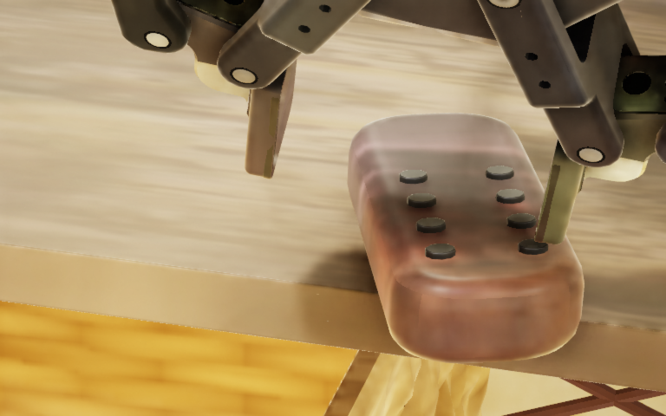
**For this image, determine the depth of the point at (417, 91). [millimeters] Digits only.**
697

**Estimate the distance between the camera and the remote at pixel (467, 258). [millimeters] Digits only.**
537

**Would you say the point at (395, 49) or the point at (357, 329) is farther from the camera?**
point at (395, 49)

